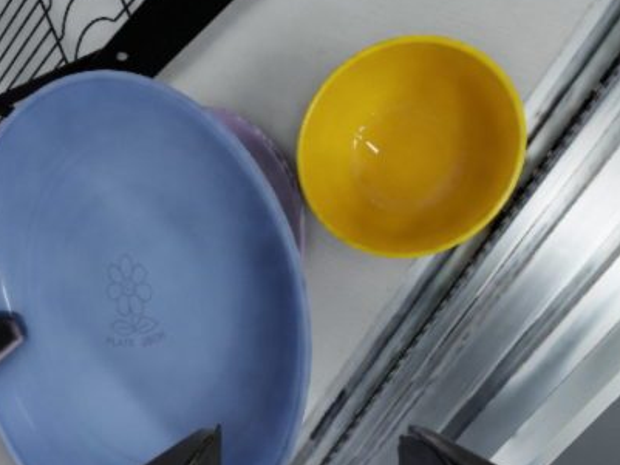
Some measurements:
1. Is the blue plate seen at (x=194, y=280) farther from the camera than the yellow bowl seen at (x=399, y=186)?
no
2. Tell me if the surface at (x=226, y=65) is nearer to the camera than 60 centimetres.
yes
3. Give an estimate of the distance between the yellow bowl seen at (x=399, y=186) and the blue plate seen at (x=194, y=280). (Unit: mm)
approx. 146 millimetres
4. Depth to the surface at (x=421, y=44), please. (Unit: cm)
approx. 17.5 centimetres
